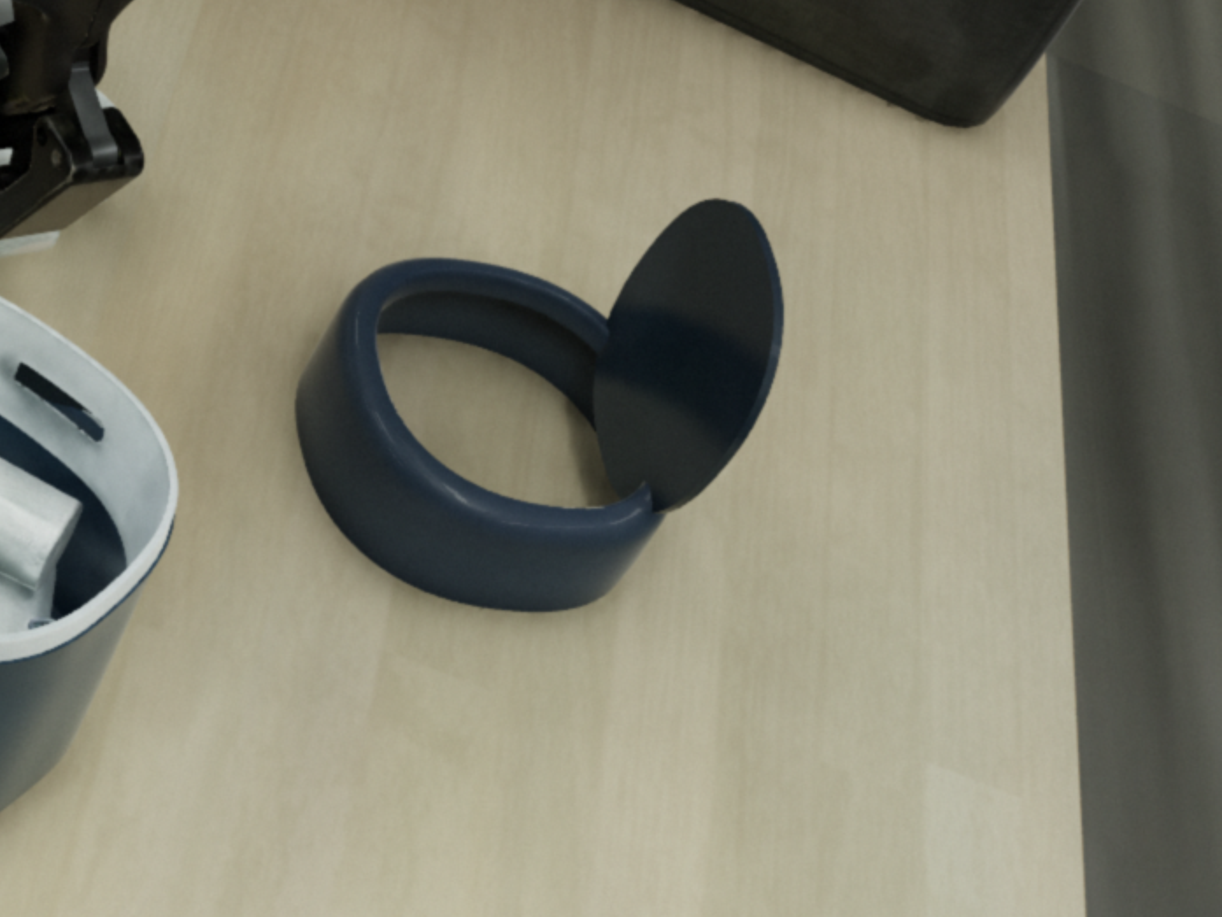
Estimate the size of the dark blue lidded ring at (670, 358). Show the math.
Real size ≈ 16.8 cm
Opposite edges: (307, 470), (774, 377)
Apparent size = √((774 - 307)² + (470 - 377)²) = 476 px
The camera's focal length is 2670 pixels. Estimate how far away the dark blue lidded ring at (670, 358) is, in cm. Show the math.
Distance = focal length × real size / apparent size = 2670 × 16.8 / 476 = 94.2 cm
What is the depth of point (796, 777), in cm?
95.9
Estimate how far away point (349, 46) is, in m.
1.128
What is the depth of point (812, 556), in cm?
103.5
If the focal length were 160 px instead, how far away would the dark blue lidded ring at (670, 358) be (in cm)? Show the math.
Distance = focal length × real size / apparent size = 160 × 16.8 / 476 = 5.6 cm
